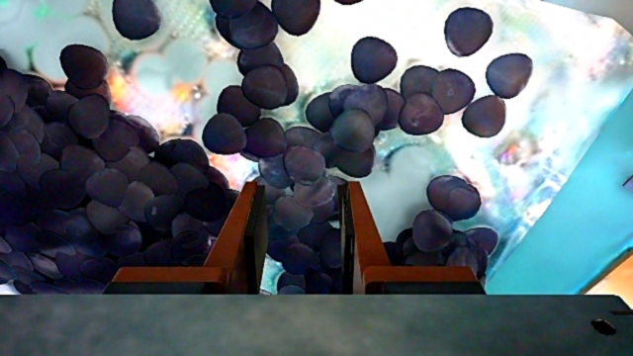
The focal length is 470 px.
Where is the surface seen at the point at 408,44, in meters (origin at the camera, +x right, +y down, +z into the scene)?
(0.039, -0.056, 0.198)

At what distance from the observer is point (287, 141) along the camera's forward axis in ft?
0.71

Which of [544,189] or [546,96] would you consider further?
[544,189]

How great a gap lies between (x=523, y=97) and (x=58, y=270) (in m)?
0.23

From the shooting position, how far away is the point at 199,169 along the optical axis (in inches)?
8.53

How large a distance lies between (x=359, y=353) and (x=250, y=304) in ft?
0.09

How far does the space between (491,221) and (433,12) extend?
107 millimetres

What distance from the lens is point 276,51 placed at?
196 millimetres

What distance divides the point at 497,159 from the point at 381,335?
154mm

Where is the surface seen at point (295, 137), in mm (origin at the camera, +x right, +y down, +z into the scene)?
(-10, -18, 214)

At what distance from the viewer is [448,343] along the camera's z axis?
8.9 cm

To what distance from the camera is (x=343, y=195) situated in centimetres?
16.6

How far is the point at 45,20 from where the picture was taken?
7.66 inches

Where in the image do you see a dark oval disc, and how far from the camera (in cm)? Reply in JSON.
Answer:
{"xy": [115, 175], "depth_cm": 20.9}

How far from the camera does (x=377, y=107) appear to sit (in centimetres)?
20.4

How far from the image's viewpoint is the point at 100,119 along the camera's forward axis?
0.20 meters

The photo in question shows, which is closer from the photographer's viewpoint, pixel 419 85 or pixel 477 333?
pixel 477 333

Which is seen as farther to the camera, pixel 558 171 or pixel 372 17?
pixel 558 171
